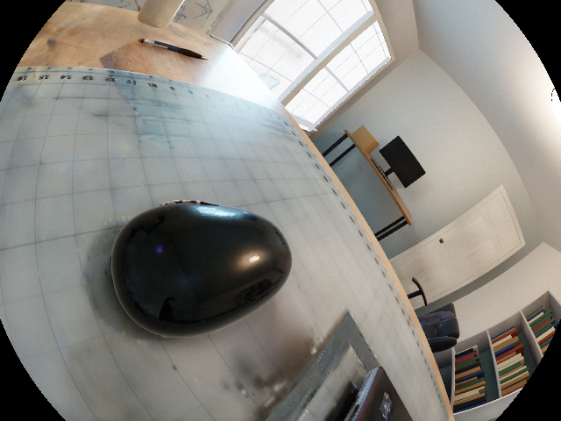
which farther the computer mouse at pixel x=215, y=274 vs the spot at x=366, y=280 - The spot at x=366, y=280
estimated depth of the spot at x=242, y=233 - 9.7 centimetres
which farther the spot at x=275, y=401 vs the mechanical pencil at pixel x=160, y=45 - The mechanical pencil at pixel x=160, y=45
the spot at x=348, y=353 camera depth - 14.4 centimetres
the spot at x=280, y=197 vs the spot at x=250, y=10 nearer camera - The spot at x=280, y=197
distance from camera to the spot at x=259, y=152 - 22.9 centimetres
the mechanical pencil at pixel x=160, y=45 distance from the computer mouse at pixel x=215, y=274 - 36.2 centimetres
